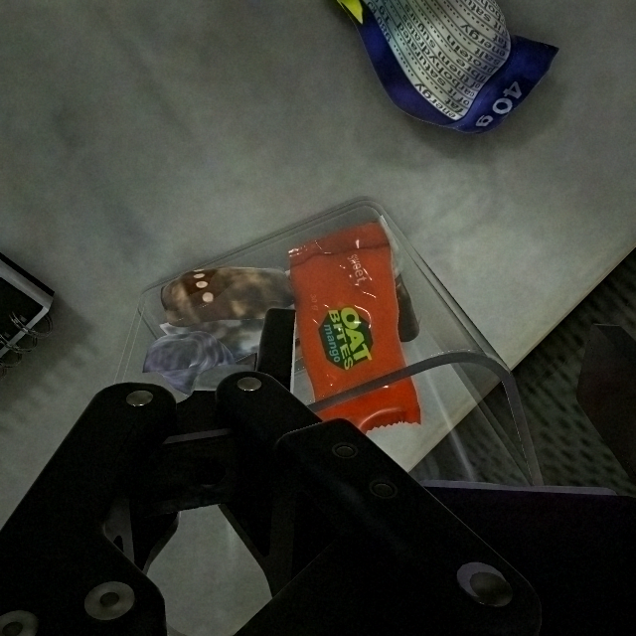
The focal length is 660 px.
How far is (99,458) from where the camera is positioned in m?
0.096

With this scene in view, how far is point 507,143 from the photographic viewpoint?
332 mm

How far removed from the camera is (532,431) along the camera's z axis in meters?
0.539

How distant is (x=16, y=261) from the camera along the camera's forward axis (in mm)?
330

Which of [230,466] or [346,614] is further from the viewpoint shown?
[230,466]

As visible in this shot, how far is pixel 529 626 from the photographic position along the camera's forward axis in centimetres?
6.8

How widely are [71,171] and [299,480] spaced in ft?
0.856

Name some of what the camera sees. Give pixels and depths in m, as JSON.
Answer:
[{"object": "brown packet", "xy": [192, 284], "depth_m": 0.319}, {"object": "black notebook", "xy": [15, 306], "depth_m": 0.319}]

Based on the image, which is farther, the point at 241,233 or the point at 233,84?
the point at 241,233

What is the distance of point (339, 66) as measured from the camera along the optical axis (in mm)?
301

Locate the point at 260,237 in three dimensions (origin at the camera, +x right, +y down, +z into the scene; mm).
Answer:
(-30, -42, 341)

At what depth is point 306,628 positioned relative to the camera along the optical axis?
72 millimetres

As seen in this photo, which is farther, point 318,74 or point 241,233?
point 241,233

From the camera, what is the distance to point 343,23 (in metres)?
0.292

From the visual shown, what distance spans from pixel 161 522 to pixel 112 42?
235mm

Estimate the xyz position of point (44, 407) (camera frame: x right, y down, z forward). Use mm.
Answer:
(-157, 52, 379)

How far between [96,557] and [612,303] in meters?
0.473

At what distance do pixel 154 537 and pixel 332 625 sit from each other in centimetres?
5.0
